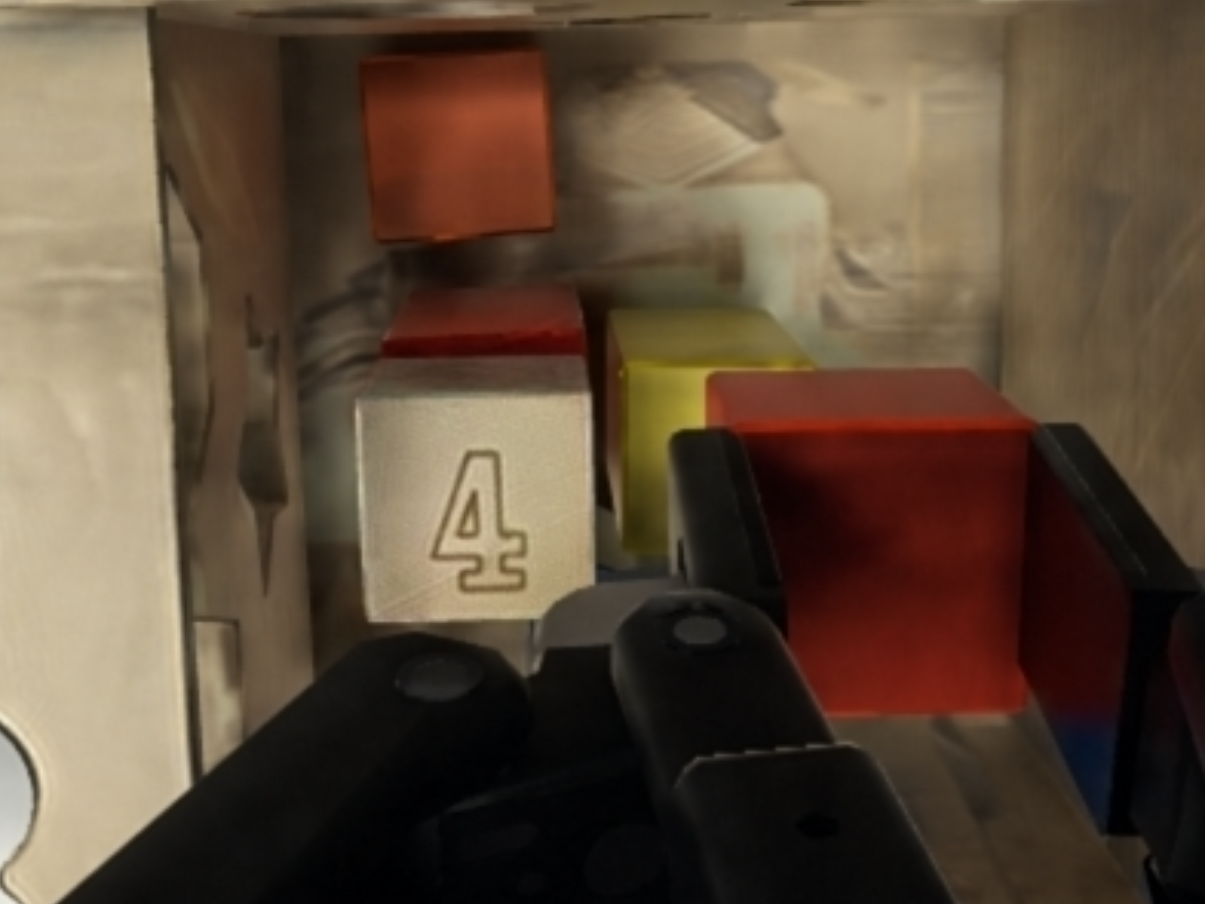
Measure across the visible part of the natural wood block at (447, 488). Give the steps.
Real size ≈ 2.9 cm
Opposite edges: (359, 491), (591, 485)
Size in the image = √((591 - 359)² + (491 - 485)²) = 232 px
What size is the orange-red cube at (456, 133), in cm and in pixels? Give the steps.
Real size ≈ 2.8 cm
Opposite edges: (450, 52), (464, 238)
Size in the image = √((464 - 450)² + (238 - 52)²) = 187 px
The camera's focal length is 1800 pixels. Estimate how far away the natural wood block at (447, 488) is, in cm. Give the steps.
Depth = focal length × real size / size in the image = 1800 × 2.9 / 232 = 22.5 cm
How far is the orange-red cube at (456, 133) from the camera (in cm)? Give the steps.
Depth = focal length × real size / size in the image = 1800 × 2.8 / 187 = 27.0 cm
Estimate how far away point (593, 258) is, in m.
0.305
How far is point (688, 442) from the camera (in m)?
0.162
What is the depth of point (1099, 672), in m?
0.143
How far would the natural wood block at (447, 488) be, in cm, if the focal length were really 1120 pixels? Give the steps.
Depth = focal length × real size / size in the image = 1120 × 2.9 / 232 = 14.0 cm
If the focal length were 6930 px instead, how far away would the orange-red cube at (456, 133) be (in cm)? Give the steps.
Depth = focal length × real size / size in the image = 6930 × 2.8 / 187 = 103.8 cm
